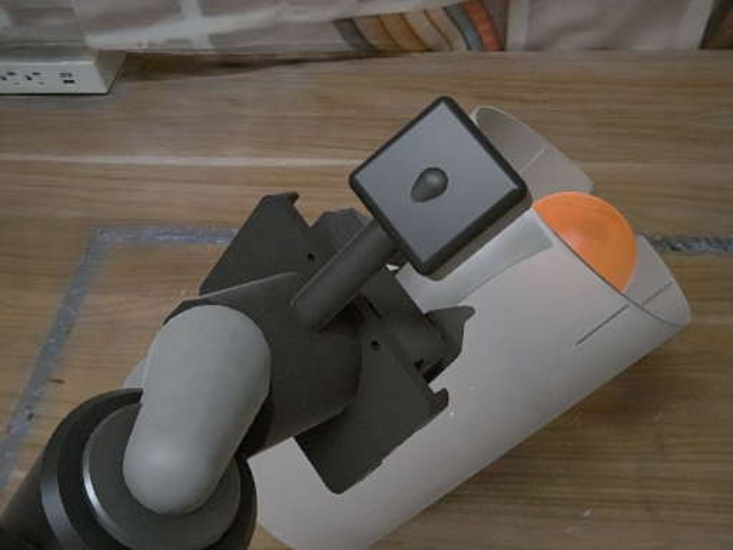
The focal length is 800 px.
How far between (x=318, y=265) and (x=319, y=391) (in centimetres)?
4.7

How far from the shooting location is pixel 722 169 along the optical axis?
0.736 m

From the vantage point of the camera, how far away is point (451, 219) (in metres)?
0.238

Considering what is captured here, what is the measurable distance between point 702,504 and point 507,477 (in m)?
0.133

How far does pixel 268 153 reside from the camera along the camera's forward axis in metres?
0.811

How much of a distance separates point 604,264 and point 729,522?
0.229 meters

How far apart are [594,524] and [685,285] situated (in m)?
0.225

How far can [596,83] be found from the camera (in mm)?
825

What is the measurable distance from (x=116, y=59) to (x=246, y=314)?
2.437 feet

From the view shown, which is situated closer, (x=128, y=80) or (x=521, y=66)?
(x=521, y=66)

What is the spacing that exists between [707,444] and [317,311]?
42.4 centimetres

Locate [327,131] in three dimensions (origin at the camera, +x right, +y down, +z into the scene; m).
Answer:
(-0.040, -0.148, 0.823)

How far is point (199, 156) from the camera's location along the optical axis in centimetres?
81.9

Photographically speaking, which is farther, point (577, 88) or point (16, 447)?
point (577, 88)

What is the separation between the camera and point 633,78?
2.705 feet

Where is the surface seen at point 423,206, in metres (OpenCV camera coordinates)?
(0.017, -0.020, 0.241)

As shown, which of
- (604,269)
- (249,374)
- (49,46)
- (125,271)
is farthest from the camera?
(49,46)

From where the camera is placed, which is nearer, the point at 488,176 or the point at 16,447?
the point at 488,176

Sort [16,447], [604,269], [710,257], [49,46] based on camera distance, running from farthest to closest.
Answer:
1. [49,46]
2. [710,257]
3. [16,447]
4. [604,269]

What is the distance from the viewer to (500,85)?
0.839 metres

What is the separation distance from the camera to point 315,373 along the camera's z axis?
0.265m

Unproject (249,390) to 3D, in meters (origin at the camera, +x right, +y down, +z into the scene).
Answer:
(-0.033, 0.033, 0.229)

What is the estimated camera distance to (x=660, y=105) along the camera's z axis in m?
0.796
